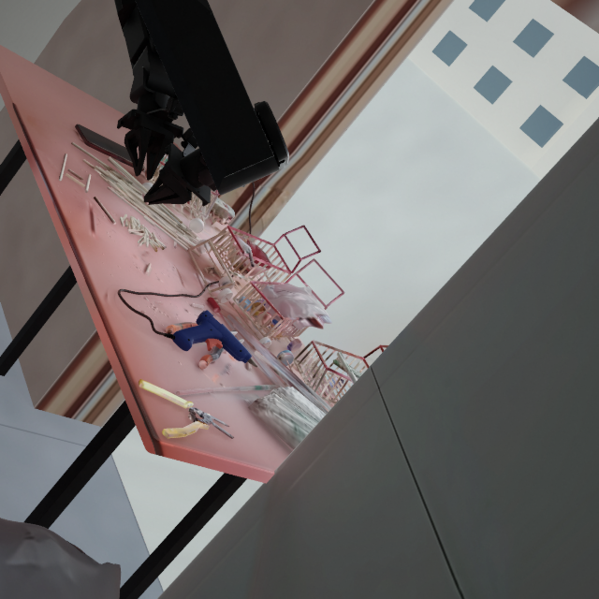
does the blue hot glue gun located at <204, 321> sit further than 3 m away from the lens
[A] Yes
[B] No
[B] No
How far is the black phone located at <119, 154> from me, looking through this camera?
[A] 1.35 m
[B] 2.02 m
[B] 2.02 m
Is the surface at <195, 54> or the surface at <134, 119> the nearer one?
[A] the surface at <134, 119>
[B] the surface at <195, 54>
[B] the surface at <195, 54>
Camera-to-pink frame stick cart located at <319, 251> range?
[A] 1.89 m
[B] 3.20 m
[A] 1.89 m
